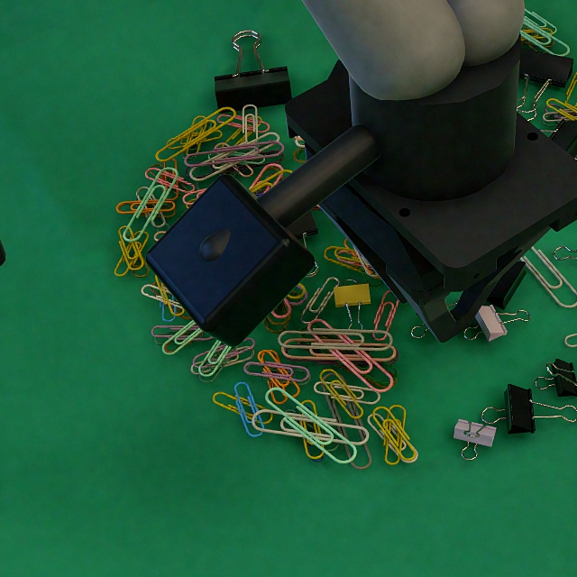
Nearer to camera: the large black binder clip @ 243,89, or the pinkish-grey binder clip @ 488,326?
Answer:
the pinkish-grey binder clip
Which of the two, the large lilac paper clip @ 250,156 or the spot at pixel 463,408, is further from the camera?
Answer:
the large lilac paper clip @ 250,156
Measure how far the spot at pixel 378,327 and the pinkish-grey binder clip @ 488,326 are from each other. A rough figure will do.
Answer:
about 0.05m
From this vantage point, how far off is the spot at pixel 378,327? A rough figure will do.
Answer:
about 0.53m
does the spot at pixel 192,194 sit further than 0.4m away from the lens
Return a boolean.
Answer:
true
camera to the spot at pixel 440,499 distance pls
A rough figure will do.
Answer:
about 0.48m
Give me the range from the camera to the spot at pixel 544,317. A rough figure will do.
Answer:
about 0.52m
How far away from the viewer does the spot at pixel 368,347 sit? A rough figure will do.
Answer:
about 0.52m
